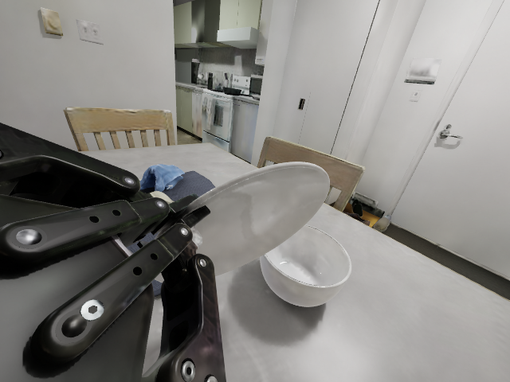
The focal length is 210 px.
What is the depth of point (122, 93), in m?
1.471
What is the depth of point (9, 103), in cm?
114.9
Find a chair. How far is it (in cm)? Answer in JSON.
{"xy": [88, 123], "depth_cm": 85.8}
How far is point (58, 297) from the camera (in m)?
0.056
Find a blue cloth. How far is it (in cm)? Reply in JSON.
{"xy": [160, 180], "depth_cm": 58.1}
